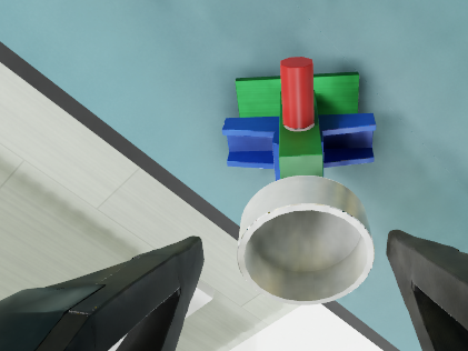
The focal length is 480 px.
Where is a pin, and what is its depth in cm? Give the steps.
Pixel: (294, 106)
Edges: (281, 93), (313, 92)
Apparent size = sqrt((313 - 281)**2 + (93 - 92)**2) = 32 px
Physical size ~ 1.3 cm
Distance from the camera = focal length * physical size / apparent size = 480 * 1.3 / 32 = 19.5 cm
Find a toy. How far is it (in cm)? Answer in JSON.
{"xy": [285, 251], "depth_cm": 18.4}
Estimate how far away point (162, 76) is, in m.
0.23
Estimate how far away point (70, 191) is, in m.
1.17
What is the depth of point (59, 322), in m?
0.09
